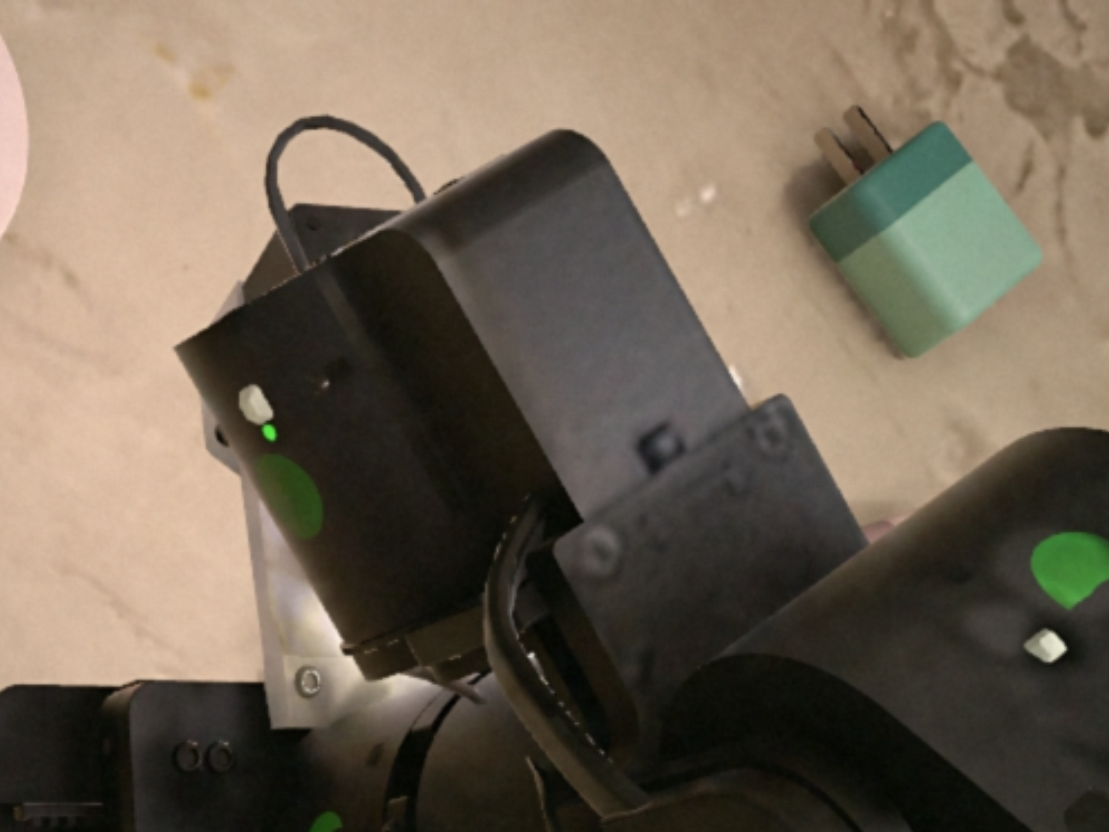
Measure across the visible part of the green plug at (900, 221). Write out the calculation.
Real size ≈ 4.4 cm
Endpoints: (838, 269), (976, 164)
Size in the image = sqrt((976 - 838)^2 + (269 - 164)^2) = 173 px
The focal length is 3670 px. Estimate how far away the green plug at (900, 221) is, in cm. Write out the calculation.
Depth = focal length * real size / size in the image = 3670 * 4.4 / 173 = 93.3 cm
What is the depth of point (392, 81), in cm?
90.2
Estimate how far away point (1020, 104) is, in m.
0.990
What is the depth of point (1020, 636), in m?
0.465
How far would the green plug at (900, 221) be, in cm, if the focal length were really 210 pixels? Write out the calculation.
Depth = focal length * real size / size in the image = 210 * 4.4 / 173 = 5.3 cm
